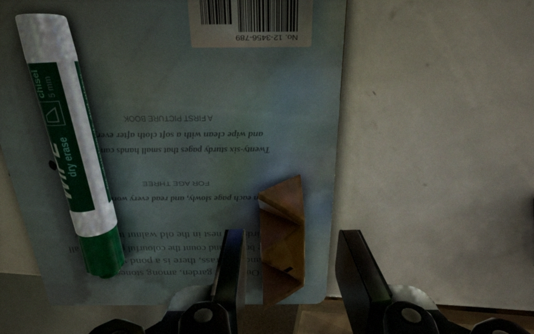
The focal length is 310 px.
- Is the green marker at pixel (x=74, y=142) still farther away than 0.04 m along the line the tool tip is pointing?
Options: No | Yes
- No
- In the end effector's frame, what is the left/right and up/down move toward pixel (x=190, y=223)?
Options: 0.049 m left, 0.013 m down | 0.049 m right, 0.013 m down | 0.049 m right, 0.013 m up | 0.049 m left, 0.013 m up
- 0.049 m left, 0.013 m down
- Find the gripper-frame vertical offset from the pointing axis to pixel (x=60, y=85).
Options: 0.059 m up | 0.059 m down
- 0.059 m up
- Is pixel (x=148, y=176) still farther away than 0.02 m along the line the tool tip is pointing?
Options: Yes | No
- Yes
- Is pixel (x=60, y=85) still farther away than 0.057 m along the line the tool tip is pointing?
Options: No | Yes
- No
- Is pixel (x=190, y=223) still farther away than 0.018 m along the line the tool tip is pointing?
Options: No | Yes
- Yes
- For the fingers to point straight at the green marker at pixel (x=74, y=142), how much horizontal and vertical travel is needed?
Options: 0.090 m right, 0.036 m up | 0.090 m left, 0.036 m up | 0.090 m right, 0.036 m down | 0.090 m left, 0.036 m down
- 0.090 m left, 0.036 m up
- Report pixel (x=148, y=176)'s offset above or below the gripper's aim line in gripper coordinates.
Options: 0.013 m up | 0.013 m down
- 0.013 m up
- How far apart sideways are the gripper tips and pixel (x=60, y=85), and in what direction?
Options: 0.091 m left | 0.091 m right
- 0.091 m left
